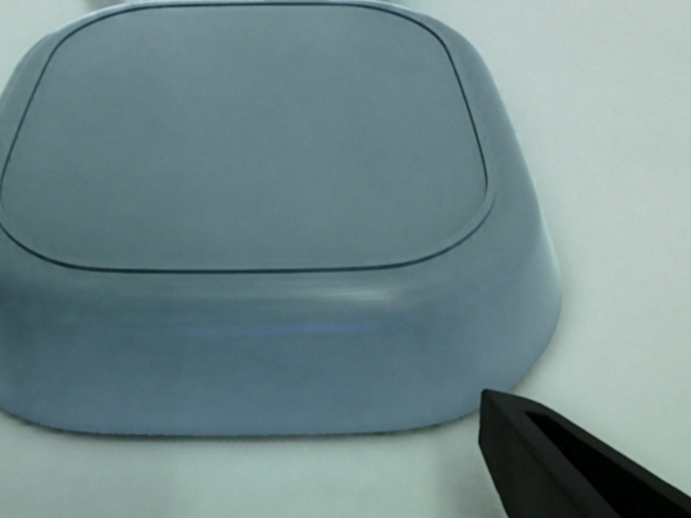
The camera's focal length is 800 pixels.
Q1. Tell me how much farther the gripper must advance to line up with the grey blue tray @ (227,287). [millimeters]
A1. around 17 mm

Q2. Is the separation between point (43,280) and the tool tip below 19 mm?
A2. no

Q3. lateral delta fingertips to point (542,358)
[millimeters]
A3. 62 mm to the right

